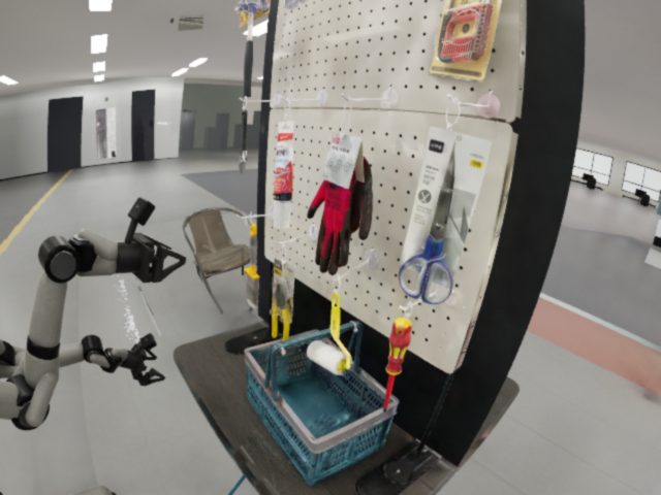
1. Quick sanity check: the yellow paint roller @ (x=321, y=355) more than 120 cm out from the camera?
No.
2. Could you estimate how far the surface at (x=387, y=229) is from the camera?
Looks like 56.5 cm.
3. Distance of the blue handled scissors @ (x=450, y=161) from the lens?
The camera is 35.8 cm from the blue handled scissors @ (x=450, y=161).
